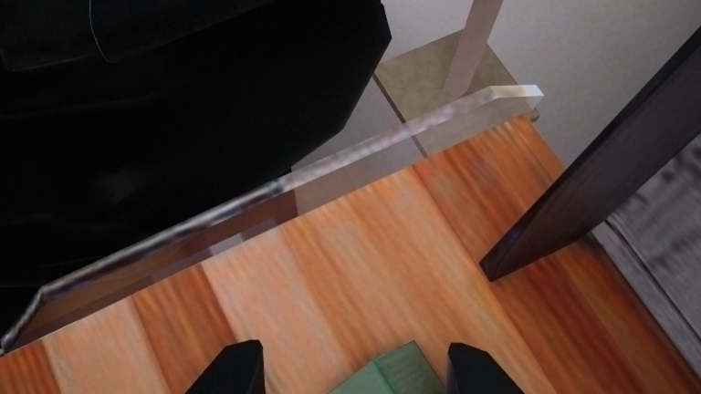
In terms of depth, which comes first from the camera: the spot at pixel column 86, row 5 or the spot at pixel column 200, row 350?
The spot at pixel column 200, row 350.

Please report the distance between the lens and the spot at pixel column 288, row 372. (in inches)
8.6 in.

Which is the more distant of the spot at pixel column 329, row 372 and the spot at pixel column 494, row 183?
The spot at pixel column 494, row 183.

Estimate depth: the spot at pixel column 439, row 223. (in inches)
9.6 in.

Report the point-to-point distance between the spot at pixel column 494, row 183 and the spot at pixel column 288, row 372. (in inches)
4.3 in.

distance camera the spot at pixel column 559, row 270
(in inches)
9.4 in.

